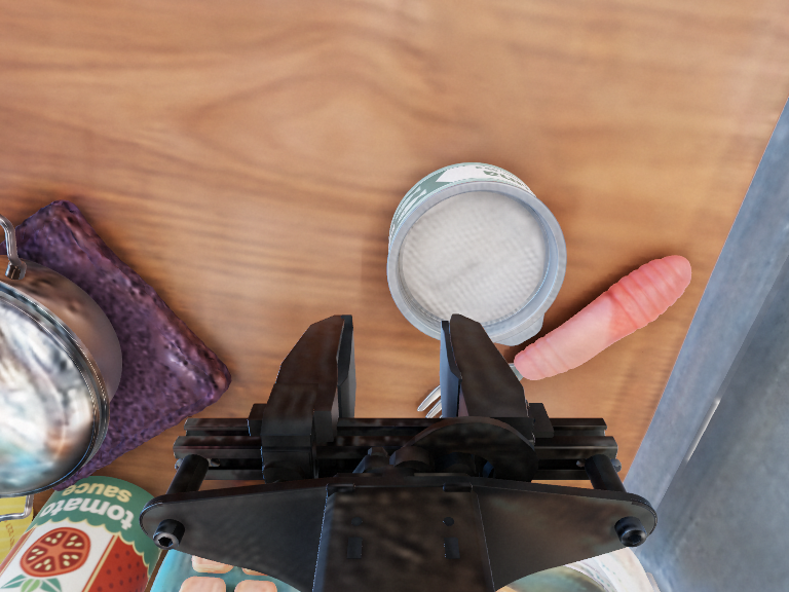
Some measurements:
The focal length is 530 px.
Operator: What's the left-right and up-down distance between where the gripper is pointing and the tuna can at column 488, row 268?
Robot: 1.4 inches to the right; 0.3 inches up
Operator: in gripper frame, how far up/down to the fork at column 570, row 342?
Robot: 1.2 inches down
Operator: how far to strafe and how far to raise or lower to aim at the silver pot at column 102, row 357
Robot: 4.6 inches to the left; 1.2 inches down
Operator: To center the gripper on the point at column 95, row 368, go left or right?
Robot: left
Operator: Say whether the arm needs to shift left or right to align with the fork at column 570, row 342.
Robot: right
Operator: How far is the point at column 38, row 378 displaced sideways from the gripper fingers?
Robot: 5.0 inches to the left
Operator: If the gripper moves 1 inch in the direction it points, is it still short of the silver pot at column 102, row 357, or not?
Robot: yes
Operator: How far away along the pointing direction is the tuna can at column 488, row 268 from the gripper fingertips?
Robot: 1.9 inches
